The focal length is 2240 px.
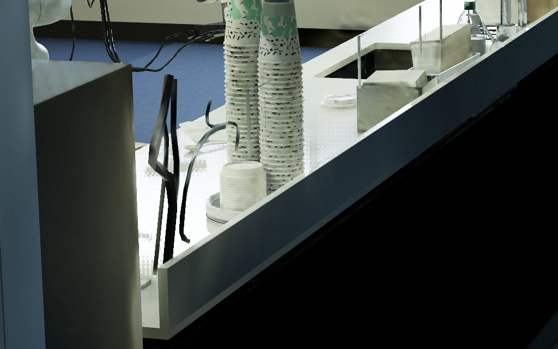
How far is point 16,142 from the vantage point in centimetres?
309.0

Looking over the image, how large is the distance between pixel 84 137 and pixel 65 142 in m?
0.067

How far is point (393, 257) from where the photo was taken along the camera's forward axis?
4.860 metres

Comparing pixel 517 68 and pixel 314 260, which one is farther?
pixel 517 68

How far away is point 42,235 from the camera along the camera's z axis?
3265mm

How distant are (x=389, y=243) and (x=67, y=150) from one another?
63.19 inches

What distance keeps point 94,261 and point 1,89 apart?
0.482 meters

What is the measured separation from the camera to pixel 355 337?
15.188ft

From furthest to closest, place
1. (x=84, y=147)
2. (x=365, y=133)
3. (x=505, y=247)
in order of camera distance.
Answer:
(x=505, y=247)
(x=365, y=133)
(x=84, y=147)

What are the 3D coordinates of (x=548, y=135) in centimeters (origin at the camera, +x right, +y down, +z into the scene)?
(74.7, -10.8, 619.7)

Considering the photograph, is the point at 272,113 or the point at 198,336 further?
the point at 272,113

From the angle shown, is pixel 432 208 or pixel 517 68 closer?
pixel 432 208

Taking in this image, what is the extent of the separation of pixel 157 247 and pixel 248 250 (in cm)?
33.4

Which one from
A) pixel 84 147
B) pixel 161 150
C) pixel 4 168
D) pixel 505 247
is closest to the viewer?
pixel 4 168

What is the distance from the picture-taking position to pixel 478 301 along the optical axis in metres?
5.567

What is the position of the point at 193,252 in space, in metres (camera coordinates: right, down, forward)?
(-0.143, 0.130, 3.750)

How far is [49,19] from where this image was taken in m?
5.481

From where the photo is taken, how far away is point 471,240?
5475mm

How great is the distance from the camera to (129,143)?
11.629 ft

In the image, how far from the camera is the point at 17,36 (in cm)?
307.6

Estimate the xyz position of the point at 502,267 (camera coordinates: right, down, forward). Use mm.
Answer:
(577, 240, 5780)

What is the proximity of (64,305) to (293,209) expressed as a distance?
947mm

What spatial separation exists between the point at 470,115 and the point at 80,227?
7.102 ft
